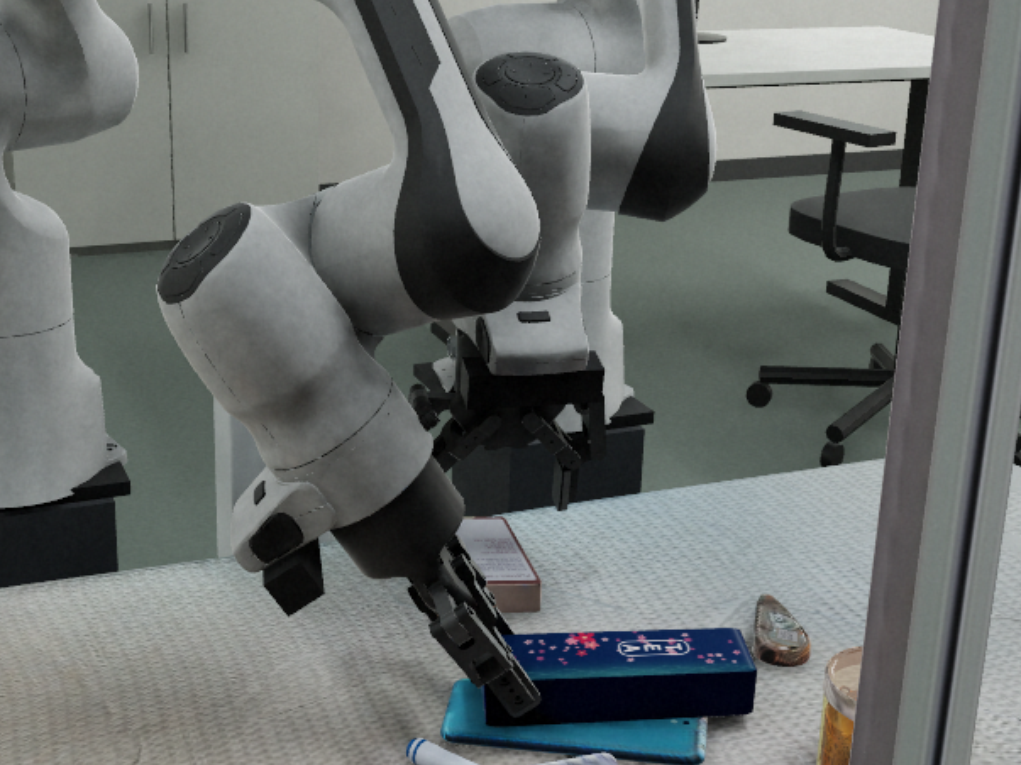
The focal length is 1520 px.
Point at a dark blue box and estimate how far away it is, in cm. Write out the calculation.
Position in the image: (610, 659)
Edges: (530, 679), (756, 668)
Apparent size = sqrt((756 - 530)^2 + (679 - 668)^2) = 226 px
True size ≈ 14.2 cm
Distance = focal length * true size / apparent size = 1520 * 14.2 / 226 = 95.5 cm
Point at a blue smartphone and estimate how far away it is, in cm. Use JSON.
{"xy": [688, 747], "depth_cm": 91.8}
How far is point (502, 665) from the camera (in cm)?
88.4
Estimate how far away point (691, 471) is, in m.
3.055
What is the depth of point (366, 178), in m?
0.873
